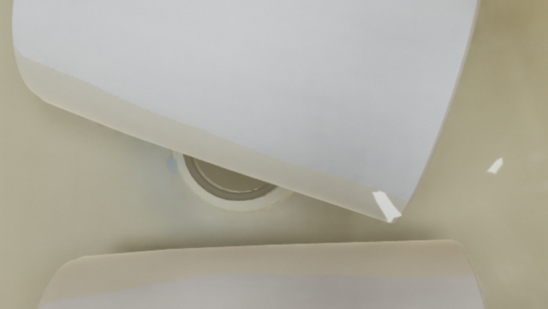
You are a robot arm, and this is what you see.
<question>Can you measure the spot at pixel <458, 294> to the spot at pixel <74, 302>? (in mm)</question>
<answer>79</answer>
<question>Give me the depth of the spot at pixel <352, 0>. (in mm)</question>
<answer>124</answer>
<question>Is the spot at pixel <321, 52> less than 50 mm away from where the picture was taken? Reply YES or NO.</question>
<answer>NO</answer>
